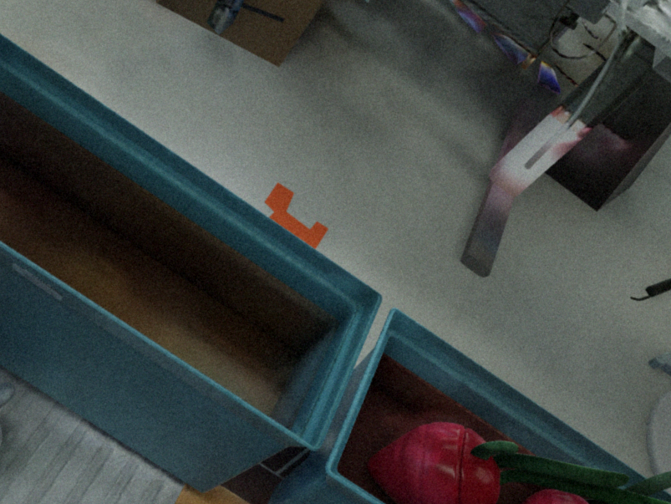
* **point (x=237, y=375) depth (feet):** 1.3
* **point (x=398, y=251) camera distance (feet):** 5.0
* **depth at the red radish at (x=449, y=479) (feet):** 1.1
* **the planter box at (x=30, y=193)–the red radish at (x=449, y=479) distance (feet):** 0.8
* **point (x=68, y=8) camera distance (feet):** 4.7
